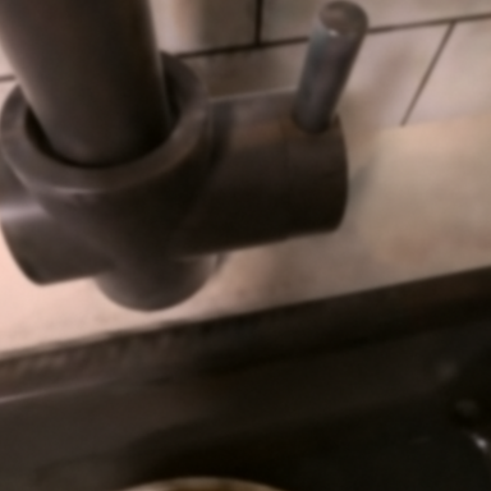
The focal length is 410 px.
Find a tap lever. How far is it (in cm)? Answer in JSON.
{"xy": [304, 105], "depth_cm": 6.9}
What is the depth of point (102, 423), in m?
0.10
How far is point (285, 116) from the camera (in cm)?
7.6
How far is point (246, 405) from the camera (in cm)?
11.5
